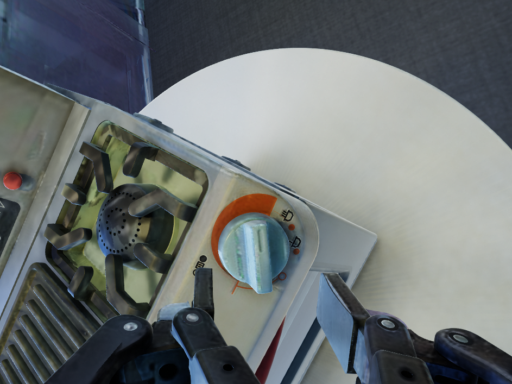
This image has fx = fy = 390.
Identify the one nearer the gripper fingertips: the spot at x=288, y=295 or the spot at x=476, y=185. Reply in plain English.
Closer one's the spot at x=288, y=295.
to reach the spot at x=94, y=292 the gripper should move how much each direction in its frame
Measure in inches. Reply in plain English.
That's 4.1 inches to the left, 2.1 inches down and 4.0 inches forward.
